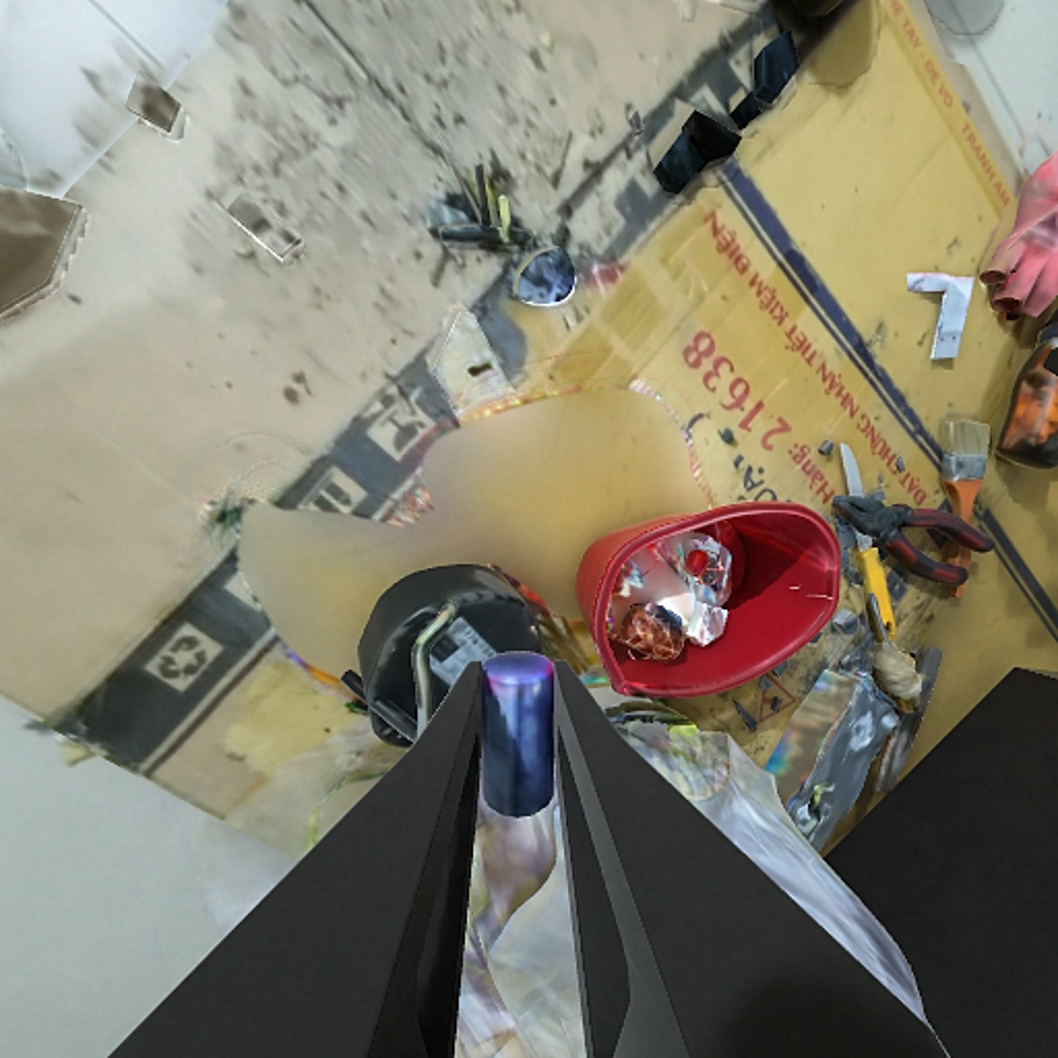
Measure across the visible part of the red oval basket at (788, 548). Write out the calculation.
True size ≈ 12.8 cm
Opposite edges: (698, 512), (727, 689)
Size in the image = sqrt((727 - 698)^2 + (689 - 512)^2) = 179 px
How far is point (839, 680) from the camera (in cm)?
41.4
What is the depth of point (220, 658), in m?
0.299
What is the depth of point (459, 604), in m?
0.252
